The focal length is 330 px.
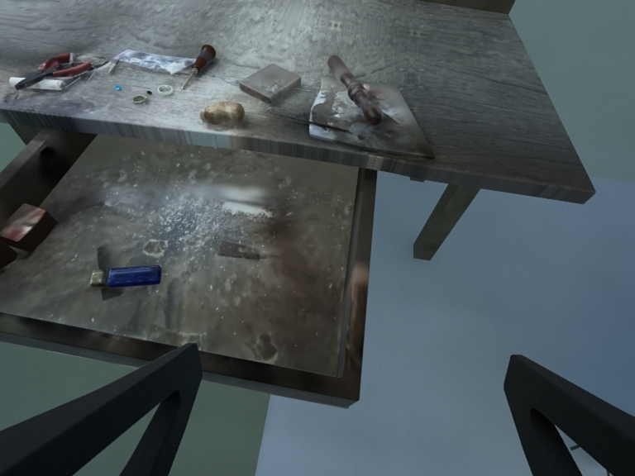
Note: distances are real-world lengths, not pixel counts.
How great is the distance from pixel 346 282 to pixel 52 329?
33.0 cm

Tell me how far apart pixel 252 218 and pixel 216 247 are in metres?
0.070

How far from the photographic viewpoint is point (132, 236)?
45.8 centimetres

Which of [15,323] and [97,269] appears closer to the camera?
[15,323]

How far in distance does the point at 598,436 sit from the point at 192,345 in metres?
0.105

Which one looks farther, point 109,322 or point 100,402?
point 109,322

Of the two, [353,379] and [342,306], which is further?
[342,306]

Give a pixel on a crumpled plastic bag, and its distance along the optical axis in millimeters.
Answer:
(173, 66), 519 millimeters

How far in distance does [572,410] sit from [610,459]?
11 mm

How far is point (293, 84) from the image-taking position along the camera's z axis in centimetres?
51.4

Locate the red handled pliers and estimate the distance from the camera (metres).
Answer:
[56,60], 0.492 metres

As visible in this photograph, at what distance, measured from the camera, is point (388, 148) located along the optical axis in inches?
17.77

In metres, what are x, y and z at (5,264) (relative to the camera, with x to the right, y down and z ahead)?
(-0.389, 0.033, 0.414)

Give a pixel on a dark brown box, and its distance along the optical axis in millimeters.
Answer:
(29, 225), 421 millimeters

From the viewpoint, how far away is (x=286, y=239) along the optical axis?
1.592ft

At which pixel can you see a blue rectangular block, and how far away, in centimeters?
(145, 276), 41.7 centimeters

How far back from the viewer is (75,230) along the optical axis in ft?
1.489

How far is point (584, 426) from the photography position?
70mm

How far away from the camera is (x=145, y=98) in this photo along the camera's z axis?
1.533ft

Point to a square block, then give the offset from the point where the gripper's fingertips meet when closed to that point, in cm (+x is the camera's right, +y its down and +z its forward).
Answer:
[273, 75], offset (-7.8, -29.3, 40.7)

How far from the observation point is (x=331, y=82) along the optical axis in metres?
0.533

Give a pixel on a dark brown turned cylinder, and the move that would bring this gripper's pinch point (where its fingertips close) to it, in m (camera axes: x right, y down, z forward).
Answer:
(360,93), offset (0.052, -0.251, 0.375)

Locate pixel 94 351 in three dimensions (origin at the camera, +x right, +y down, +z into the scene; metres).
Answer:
(-0.220, 0.112, 0.328)
